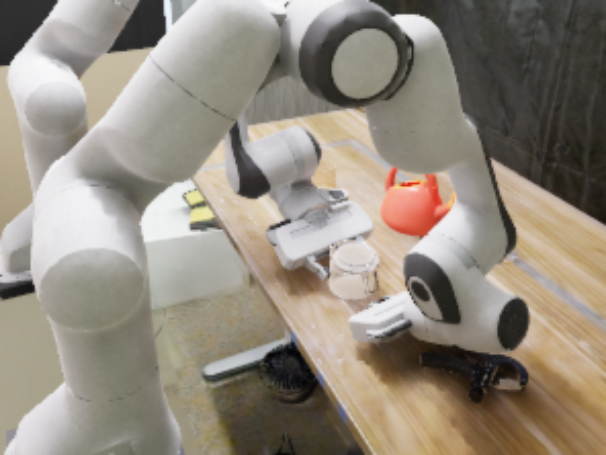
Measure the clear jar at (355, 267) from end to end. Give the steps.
Physical span ≈ 10.6 cm
Opposite edges: (355, 240), (355, 301)
Span in the image = 301 - 240 = 61 px
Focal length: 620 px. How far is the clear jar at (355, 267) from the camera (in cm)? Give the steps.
Depth = focal length * physical span / span in the image = 620 * 10.6 / 61 = 107.7 cm
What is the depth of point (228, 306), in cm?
242.6
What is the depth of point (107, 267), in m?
0.555
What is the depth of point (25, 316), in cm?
238.5
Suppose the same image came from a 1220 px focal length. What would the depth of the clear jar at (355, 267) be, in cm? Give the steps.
Depth = focal length * physical span / span in the image = 1220 * 10.6 / 61 = 212.0 cm
